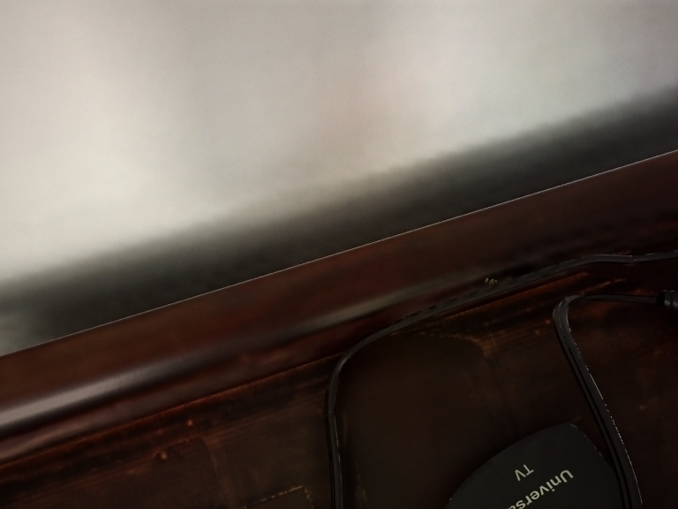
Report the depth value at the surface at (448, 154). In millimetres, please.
Looks like 299 mm.
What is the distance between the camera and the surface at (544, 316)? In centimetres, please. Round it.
Approximately 27 cm.
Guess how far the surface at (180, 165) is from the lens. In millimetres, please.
245 mm, roughly.
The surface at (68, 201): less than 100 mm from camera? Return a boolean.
false
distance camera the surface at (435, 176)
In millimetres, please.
It's about 310 mm away.
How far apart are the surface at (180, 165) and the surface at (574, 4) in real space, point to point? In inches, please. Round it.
Close to 6 in.
